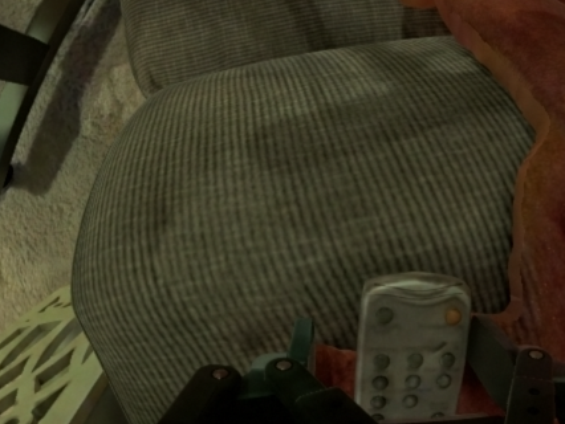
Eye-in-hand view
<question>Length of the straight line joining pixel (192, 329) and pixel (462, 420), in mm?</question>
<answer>133 mm.</answer>
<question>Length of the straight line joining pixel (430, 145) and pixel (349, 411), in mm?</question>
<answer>148 mm.</answer>
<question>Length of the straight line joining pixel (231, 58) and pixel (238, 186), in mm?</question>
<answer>270 mm.</answer>
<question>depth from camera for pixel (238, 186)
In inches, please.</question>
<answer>7.8 in.</answer>
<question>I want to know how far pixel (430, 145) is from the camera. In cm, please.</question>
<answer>19.5 cm.</answer>
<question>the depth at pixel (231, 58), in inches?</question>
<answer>16.5 in.</answer>
